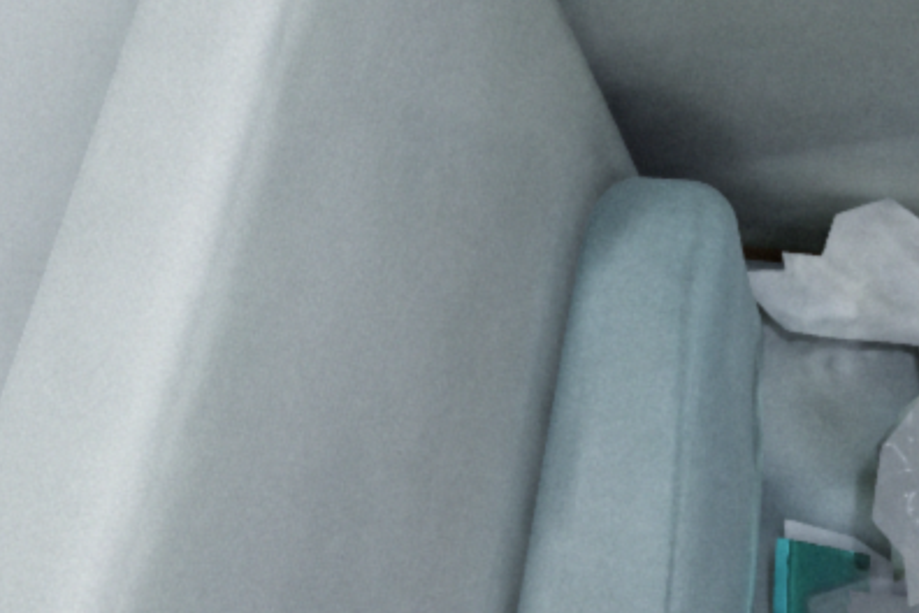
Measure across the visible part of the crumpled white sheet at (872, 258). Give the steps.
True size ~ 11.4 cm
Edge pixels: (865, 341), (877, 202)
Apparent size = sqrt((877 - 865)**2 + (341 - 202)**2) = 140 px
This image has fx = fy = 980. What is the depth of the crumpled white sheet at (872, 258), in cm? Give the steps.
Distance from the camera = focal length * true size / apparent size = 980 * 11.4 / 140 = 79.8 cm
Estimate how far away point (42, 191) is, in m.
0.338
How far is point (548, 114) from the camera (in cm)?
60.2
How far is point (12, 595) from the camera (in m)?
0.267
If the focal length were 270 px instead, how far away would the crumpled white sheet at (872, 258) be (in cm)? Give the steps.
Distance from the camera = focal length * true size / apparent size = 270 * 11.4 / 140 = 22.0 cm
